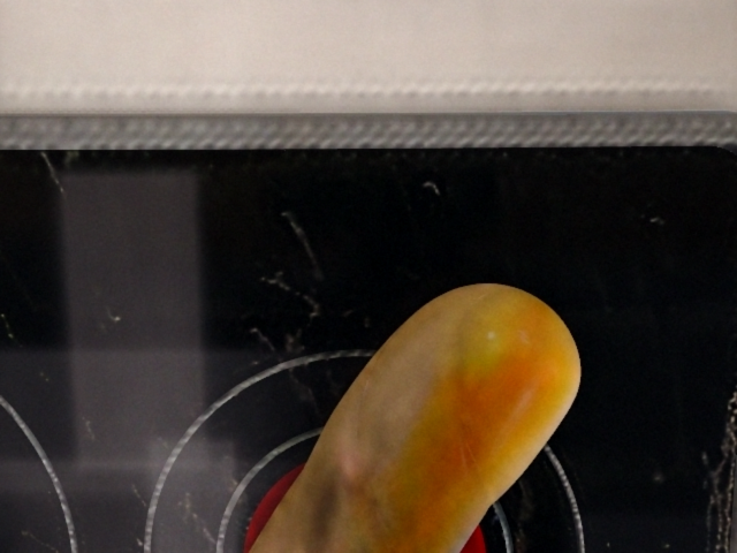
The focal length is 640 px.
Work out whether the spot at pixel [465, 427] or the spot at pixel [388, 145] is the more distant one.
spot at pixel [388, 145]
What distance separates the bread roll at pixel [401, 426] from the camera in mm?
102
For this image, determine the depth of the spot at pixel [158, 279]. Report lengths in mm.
127
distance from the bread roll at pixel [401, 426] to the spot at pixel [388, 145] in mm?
53
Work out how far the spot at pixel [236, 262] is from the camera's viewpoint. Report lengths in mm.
126
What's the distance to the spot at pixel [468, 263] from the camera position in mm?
125
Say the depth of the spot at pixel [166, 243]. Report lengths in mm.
126
